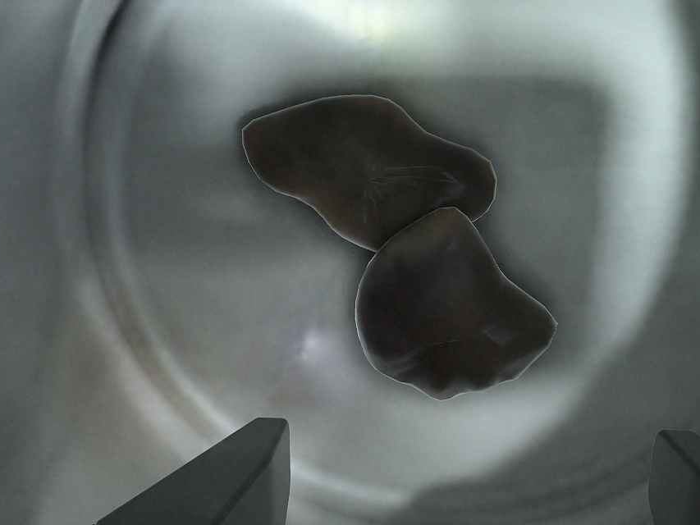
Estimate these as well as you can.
From where the picture was taken, pixel x=601, y=169 is about 16.2 cm away.
In this image, the depth of pixel x=68, y=196 is roughly 16.1 cm.
The camera is separated from pixel x=200, y=118 by 16.2 cm.
The distance separating pixel x=505, y=6 and pixel x=269, y=125 is roughly 4.7 cm.
Between pixel x=590, y=436 and pixel x=601, y=169, the distance is 5.7 cm.
